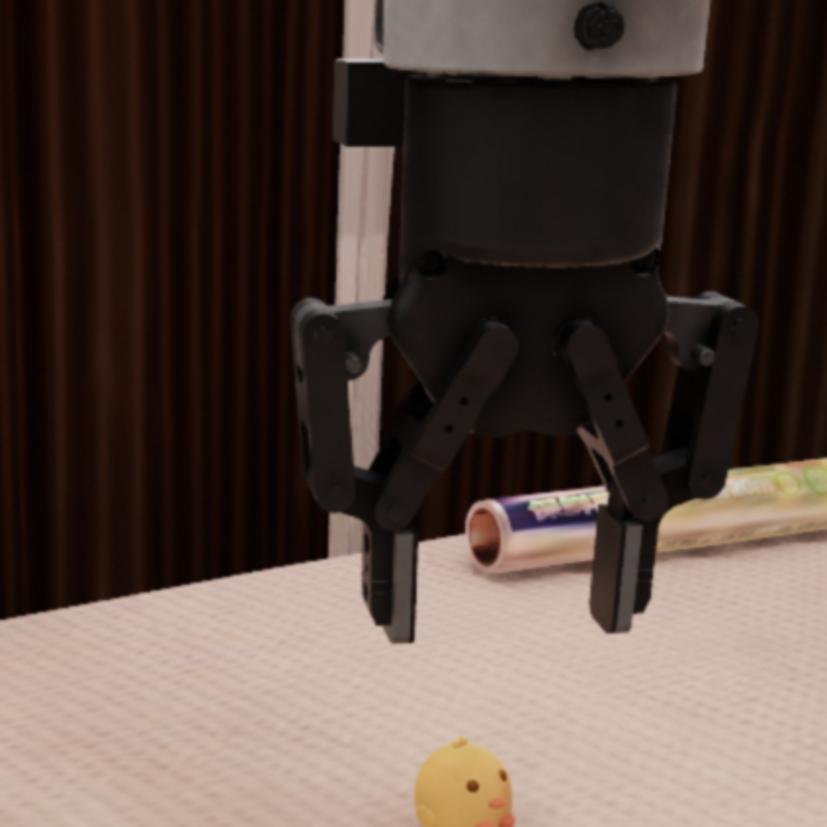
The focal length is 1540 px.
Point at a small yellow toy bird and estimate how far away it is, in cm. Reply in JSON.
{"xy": [464, 796], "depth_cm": 51.8}
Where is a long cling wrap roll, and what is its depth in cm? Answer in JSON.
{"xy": [800, 485], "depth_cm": 89.2}
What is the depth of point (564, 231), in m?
0.410
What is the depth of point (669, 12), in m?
0.392
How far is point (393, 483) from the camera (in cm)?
45.6
